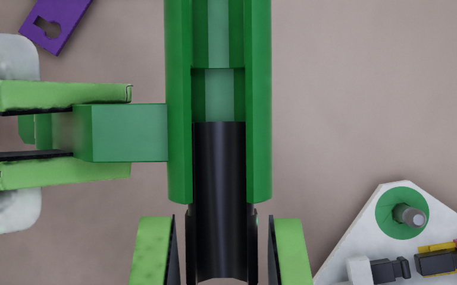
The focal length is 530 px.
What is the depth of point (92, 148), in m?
0.126
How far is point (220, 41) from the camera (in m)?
0.135
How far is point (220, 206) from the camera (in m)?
0.138
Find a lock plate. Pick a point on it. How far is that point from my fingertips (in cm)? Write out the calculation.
Where the fingertips would meet: pixel (223, 248), depth ~ 13.3 cm
Lock plate: pixel (63, 13), depth ~ 34.5 cm
Ahead = object depth - fingertip depth = 34.5 - 13.3 = 21.2 cm
Right of the fingertips ~ -10.5 cm
Down from the fingertips ~ -11.0 cm
Distance = sqrt(ahead**2 + right**2 + down**2) = sqrt(21.2**2 + (-10.5)**2 + (-11.0)**2) = 26.1 cm
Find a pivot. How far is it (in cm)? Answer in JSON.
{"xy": [409, 212], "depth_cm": 28.1}
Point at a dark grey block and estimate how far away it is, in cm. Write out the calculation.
Pixel: (438, 262)
Edge pixels: (435, 251), (438, 274)
Apparent span = sqrt((438 - 435)**2 + (274 - 251)**2) = 23 px
Real span ~ 1.3 cm
Depth = focal length * real span / apparent span = 530 * 1.3 / 23 = 30.0 cm
